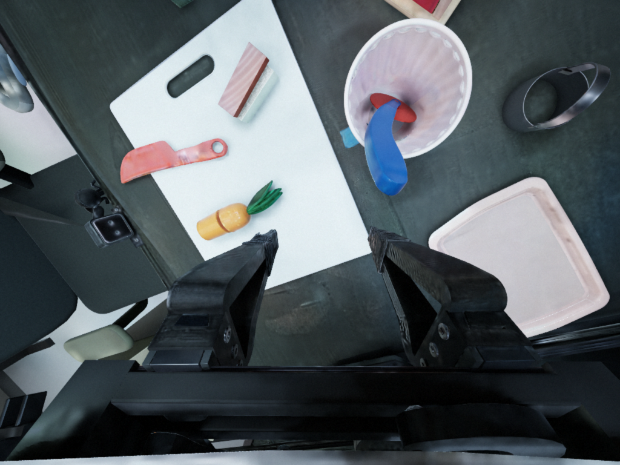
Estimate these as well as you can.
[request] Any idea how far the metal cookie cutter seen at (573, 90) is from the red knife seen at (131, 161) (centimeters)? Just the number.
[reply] 56.8
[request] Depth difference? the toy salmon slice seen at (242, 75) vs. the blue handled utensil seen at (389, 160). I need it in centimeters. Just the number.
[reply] 9.0
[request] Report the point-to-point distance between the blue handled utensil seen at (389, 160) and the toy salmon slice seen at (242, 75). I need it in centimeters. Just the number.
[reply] 20.9
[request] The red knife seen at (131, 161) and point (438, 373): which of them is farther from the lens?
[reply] red knife seen at (131, 161)
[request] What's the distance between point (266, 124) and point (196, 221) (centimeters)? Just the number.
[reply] 19.5
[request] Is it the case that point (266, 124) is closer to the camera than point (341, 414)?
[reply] No
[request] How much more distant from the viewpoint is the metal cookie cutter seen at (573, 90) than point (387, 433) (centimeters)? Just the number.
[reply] 16.2
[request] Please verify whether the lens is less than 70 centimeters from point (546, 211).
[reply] Yes
